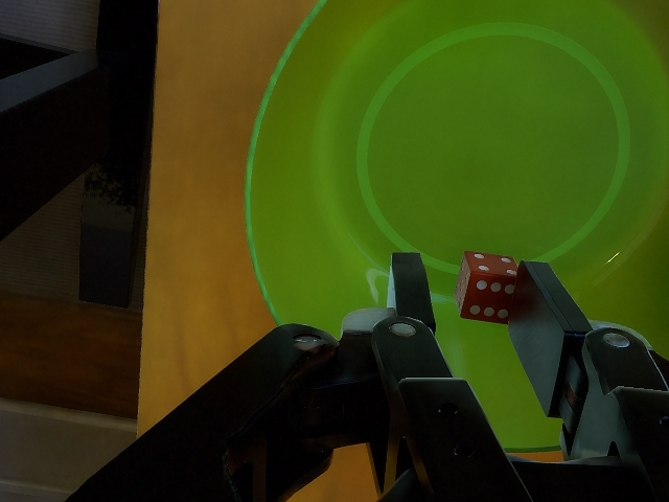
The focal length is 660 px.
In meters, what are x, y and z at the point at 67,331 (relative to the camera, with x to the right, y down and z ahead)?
(-0.448, 0.134, 1.105)

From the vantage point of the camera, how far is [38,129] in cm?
55.3

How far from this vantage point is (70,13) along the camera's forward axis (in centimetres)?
89.2

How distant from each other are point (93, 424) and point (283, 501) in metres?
1.15

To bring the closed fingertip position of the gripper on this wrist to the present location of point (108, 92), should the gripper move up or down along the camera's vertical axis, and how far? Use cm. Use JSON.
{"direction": "up", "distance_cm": 18.3}

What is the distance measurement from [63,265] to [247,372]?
102.8cm

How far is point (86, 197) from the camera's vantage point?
855 millimetres

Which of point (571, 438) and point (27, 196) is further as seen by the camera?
point (27, 196)

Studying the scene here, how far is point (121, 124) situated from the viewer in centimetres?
79.2

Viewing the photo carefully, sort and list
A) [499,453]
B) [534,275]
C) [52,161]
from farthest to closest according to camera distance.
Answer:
[52,161] → [534,275] → [499,453]

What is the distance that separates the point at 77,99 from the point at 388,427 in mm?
595

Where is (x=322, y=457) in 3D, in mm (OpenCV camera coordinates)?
(-2, 39, 126)

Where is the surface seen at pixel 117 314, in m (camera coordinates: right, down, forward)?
(-0.358, 0.104, 1.089)

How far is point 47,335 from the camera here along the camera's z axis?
3.642 feet

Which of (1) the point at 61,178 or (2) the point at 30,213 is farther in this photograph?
(1) the point at 61,178

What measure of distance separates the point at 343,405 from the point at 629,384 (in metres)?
0.05

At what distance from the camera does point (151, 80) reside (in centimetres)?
79.6

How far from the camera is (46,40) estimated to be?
0.91 m

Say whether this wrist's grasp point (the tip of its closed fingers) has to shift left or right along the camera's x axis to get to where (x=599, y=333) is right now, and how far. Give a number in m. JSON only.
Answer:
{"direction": "right", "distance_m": 0.018}

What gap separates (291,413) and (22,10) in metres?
0.94

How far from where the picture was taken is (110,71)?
71.5 cm

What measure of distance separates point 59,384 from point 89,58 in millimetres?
650

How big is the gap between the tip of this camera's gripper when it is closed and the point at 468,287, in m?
0.003

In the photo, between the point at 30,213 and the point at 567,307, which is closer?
the point at 567,307

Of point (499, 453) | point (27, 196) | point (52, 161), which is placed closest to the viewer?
point (499, 453)

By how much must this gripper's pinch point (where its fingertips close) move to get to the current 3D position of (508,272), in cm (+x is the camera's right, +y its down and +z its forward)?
(1.3, -0.5, 0.4)

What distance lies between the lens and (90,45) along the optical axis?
0.91 metres
